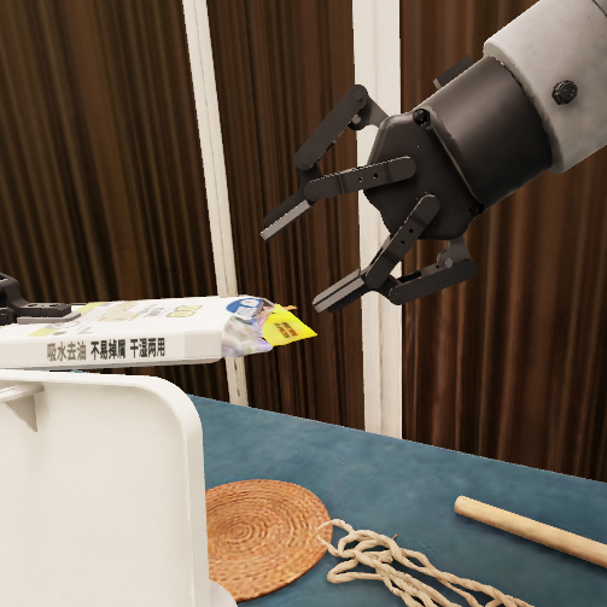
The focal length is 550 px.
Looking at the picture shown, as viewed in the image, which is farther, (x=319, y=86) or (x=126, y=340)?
(x=319, y=86)

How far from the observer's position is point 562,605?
14.12 inches

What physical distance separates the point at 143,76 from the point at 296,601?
1.060 m

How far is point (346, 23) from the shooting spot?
802 millimetres

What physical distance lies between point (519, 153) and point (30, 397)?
10.34 inches

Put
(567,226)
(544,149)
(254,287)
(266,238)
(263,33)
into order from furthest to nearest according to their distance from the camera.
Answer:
(254,287) > (263,33) > (567,226) > (266,238) > (544,149)

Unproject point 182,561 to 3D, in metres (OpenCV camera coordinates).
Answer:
(-0.039, 0.084, 0.176)

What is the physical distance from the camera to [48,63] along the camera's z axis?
1.123 m

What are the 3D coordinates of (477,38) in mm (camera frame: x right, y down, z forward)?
(244, -368, 777)

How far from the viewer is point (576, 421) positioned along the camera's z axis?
963mm

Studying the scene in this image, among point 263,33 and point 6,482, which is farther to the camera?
point 263,33

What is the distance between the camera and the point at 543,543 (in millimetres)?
413

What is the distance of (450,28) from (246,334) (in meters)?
0.612

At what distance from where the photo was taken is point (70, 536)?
18.8 cm

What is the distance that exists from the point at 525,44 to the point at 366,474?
1.326 ft

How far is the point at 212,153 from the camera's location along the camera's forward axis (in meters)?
1.199

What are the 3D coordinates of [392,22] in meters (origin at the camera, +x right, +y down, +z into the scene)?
(0.121, -0.371, 0.753)

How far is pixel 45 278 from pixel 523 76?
113.6 cm

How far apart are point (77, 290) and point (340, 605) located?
3.342 feet

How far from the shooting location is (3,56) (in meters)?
1.107

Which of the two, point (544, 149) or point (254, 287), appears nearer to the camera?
point (544, 149)

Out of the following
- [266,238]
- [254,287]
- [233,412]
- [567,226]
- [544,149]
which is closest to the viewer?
[544,149]

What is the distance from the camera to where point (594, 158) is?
0.844 metres
